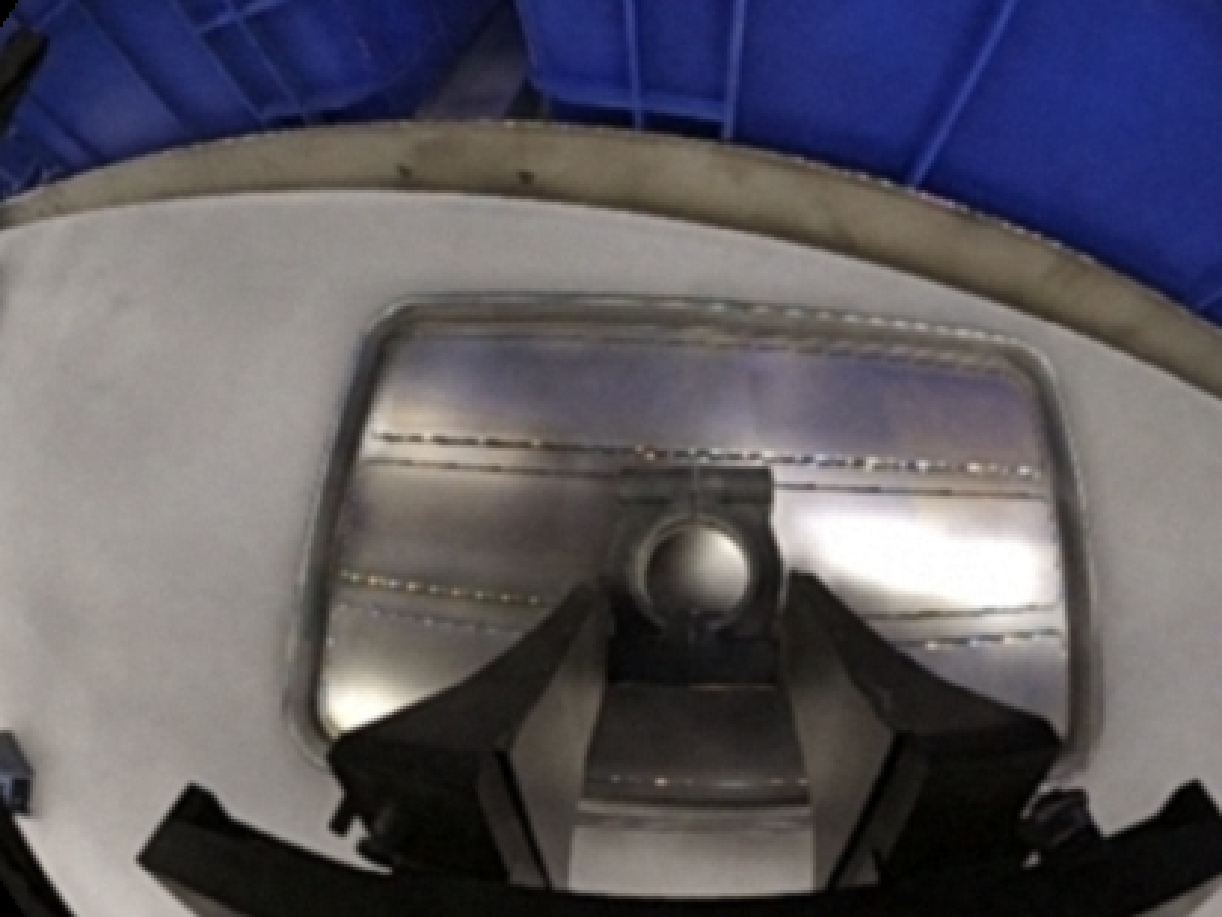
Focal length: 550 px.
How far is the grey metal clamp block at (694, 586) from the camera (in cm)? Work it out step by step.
Actual span ≈ 5.0 cm
Endpoints: (694, 466), (694, 688)
Span in pixels = 688 − 466 = 222 px
Distance from the camera = focal length × actual span ÷ span in pixels = 550 × 5.0 ÷ 222 = 12.4 cm
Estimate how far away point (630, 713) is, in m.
0.126
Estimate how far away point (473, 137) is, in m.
0.170
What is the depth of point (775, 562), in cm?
12.0
